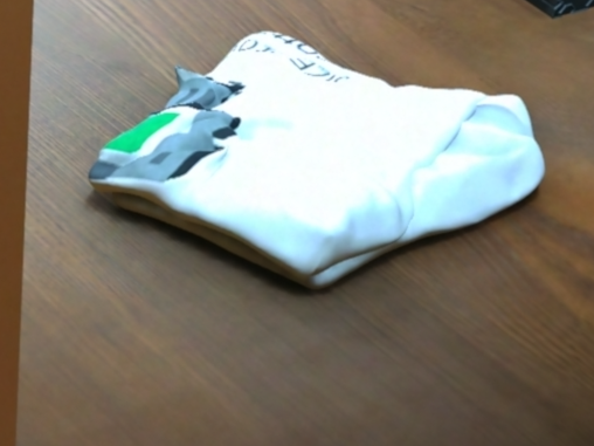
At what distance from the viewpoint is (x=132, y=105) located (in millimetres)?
1239

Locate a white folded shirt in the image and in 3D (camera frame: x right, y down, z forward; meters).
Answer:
(276, 109), at (-0.010, -0.055, 1.168)

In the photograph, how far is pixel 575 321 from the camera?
1.112 metres

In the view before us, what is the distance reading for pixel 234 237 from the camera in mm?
1112

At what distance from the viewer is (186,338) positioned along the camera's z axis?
1072 millimetres

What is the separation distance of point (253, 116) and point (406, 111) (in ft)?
0.246

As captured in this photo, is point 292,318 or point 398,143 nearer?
point 292,318

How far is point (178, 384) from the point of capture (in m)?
1.043

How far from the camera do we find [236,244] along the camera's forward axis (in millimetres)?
1118

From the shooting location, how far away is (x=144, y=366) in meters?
1.052

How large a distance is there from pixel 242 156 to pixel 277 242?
5.2cm

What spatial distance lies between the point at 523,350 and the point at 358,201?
102 mm

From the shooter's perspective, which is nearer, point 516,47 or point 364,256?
point 364,256

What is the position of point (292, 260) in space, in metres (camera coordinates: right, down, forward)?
(-0.002, 0.017, 1.095)

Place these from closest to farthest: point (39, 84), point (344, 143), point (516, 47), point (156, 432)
point (156, 432) → point (344, 143) → point (39, 84) → point (516, 47)

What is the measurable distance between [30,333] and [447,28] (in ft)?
1.233

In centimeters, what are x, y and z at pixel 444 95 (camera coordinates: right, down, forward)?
(7.4, -6.3, 120.8)

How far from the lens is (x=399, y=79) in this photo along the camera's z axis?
1289 millimetres
